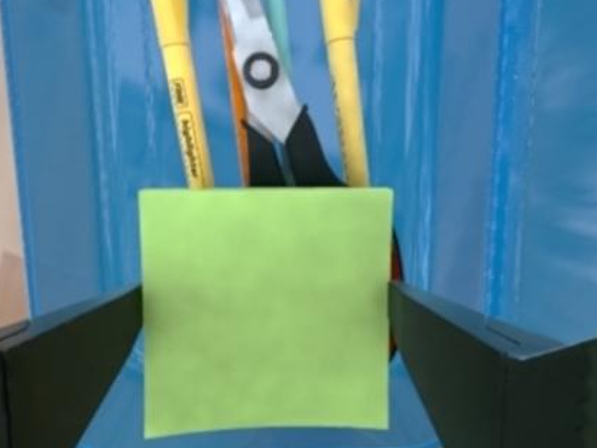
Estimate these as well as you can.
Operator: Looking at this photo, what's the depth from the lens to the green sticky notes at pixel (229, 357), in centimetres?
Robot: About 11.1 cm
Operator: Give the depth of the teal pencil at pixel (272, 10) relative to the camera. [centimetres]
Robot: About 10.8 cm
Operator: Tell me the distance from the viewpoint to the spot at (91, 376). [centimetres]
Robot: About 8.4 cm
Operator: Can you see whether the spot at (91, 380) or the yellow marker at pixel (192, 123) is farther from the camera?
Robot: The yellow marker at pixel (192, 123)
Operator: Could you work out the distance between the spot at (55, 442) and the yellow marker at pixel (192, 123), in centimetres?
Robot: About 9.1 cm
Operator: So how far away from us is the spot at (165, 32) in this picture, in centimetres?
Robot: About 10.5 cm
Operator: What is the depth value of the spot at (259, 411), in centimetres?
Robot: About 11.6 cm
